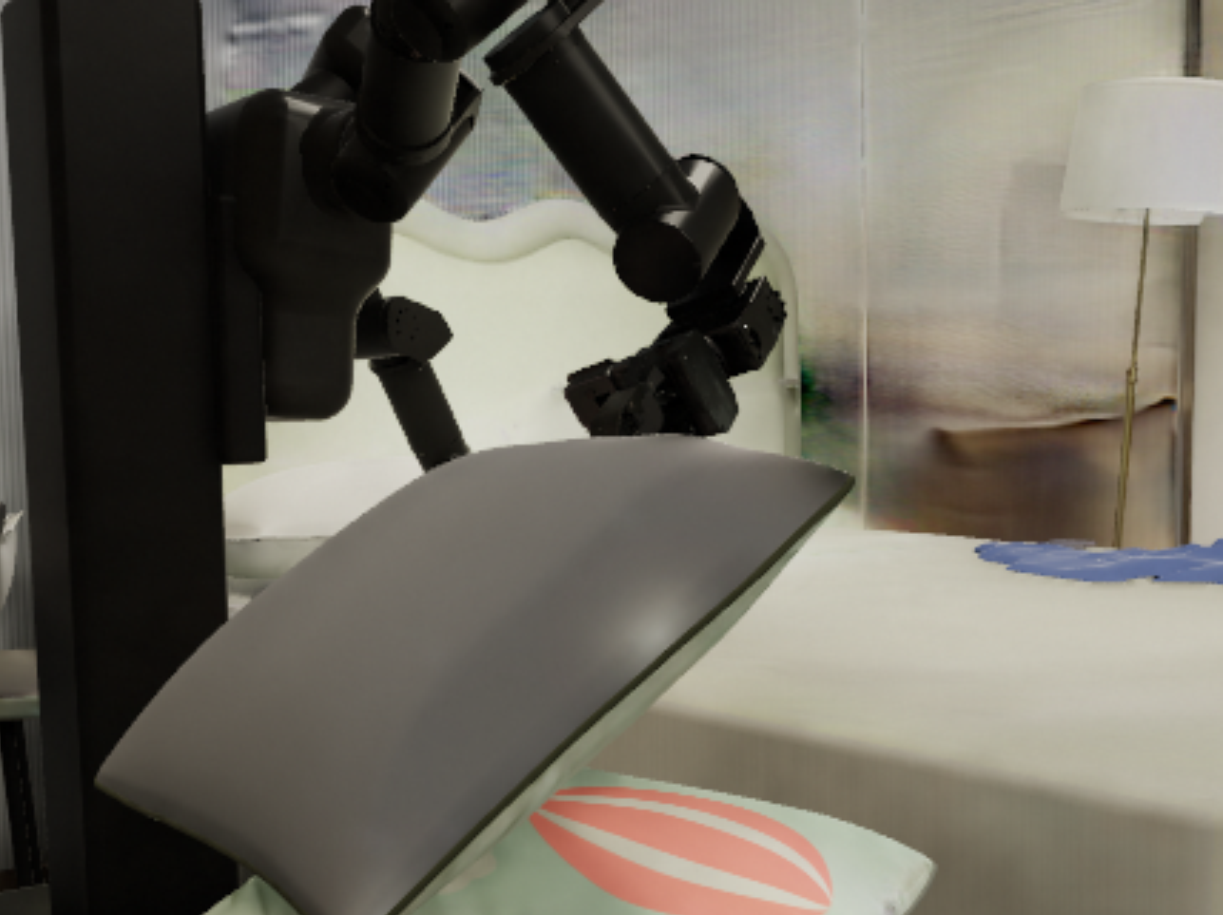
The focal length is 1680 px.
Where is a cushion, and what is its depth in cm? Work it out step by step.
Location: (454, 671)
Edges: (228, 855), (690, 436)
Apparent size = √((690 - 228)² + (855 - 436)²) = 624 px
Physical size ≈ 38.2 cm
Depth = focal length × physical size / apparent size = 1680 × 38.2 / 624 = 102.8 cm
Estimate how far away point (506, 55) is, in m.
1.286
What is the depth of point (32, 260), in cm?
166.1
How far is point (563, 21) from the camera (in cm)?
128.0
